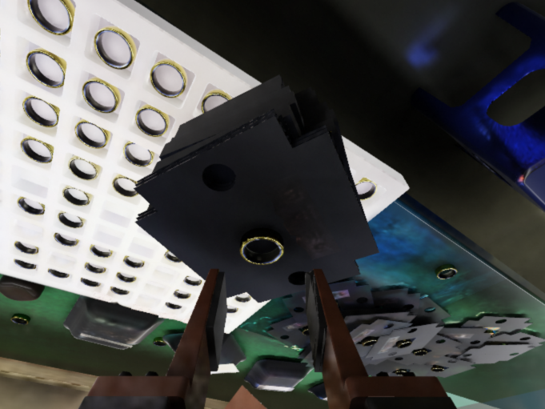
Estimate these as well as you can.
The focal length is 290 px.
<question>What is the distance between the camera and the black box seen at (262, 377)?</question>
<answer>555 mm</answer>
<question>What is the distance between the camera and pixel (74, 128)?</question>
<answer>215 mm</answer>
<question>What is the distance between the camera and pixel (31, 185)?</question>
<answer>252 mm</answer>
<question>What is the distance between the camera and pixel (418, 119)?</question>
<answer>1055 mm</answer>
<question>What is the distance between the camera and pixel (165, 340)?</question>
<answer>470 mm</answer>
<question>What is the distance between the camera and pixel (54, 202)?</question>
<answer>255 mm</answer>
